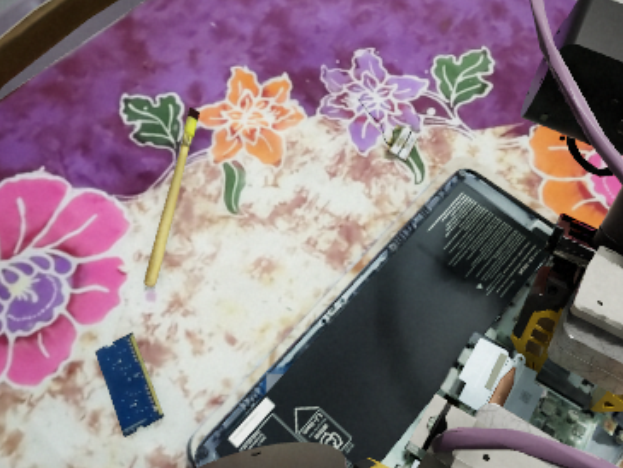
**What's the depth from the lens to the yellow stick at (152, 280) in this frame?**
19.0 in

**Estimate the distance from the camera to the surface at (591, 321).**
10.9 in

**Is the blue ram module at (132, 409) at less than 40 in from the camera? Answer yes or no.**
Yes

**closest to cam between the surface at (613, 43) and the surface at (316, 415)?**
The surface at (613, 43)

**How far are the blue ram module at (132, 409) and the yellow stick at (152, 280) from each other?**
3.7 in

